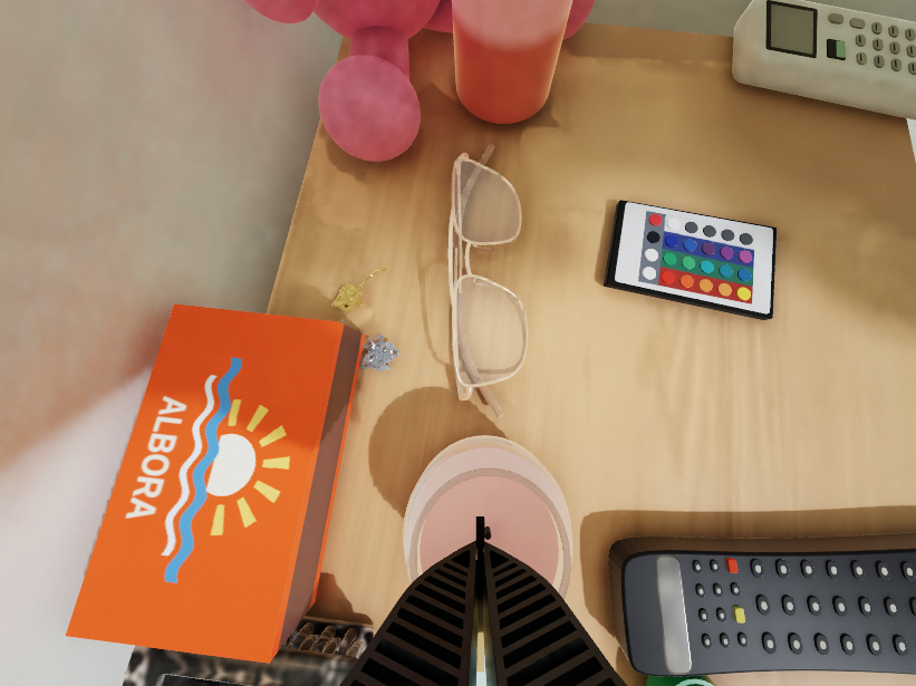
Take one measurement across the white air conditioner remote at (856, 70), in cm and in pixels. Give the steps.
Physical size ≈ 5.8 cm
Endpoints: (849, 105), (868, 13)
Size in the image = √((868 − 849)² + (105 − 13)²) = 94 px
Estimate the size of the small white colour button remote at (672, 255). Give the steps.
Physical size ≈ 9.3 cm
Endpoints: (610, 245), (775, 274)
Size in the image = √((775 − 610)² + (274 − 245)²) = 168 px
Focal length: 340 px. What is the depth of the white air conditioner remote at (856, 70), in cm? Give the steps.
Depth = focal length × physical size / size in the image = 340 × 5.8 / 94 = 21.0 cm
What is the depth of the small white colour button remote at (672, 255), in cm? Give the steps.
Depth = focal length × physical size / size in the image = 340 × 9.3 / 168 = 18.8 cm
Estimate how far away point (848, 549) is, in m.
0.15
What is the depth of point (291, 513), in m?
0.14
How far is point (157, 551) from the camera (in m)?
0.13
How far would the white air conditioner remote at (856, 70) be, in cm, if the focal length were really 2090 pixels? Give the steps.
Depth = focal length × physical size / size in the image = 2090 × 5.8 / 94 = 129.0 cm
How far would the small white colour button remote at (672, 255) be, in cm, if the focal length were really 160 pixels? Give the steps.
Depth = focal length × physical size / size in the image = 160 × 9.3 / 168 = 8.9 cm
